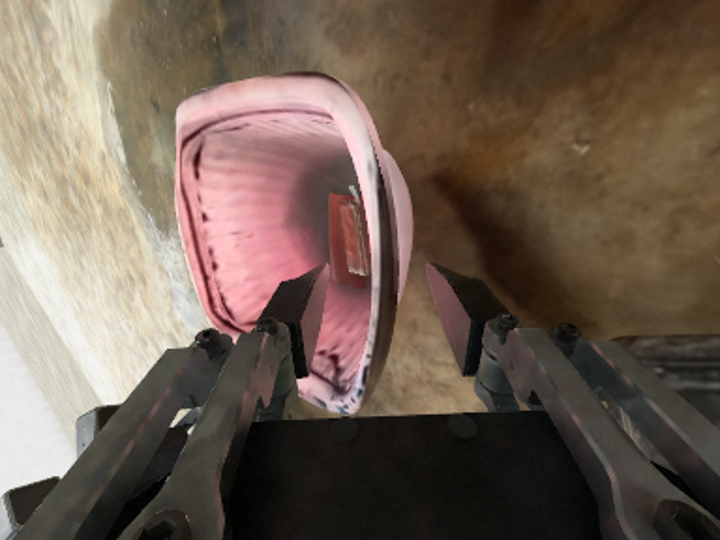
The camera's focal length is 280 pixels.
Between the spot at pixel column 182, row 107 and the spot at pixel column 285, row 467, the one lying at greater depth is the spot at pixel column 182, row 107.
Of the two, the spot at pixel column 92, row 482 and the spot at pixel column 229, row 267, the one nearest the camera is the spot at pixel column 92, row 482.
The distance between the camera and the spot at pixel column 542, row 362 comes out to 4.9 cm.
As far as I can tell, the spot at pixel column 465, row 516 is 3.4 cm from the camera.
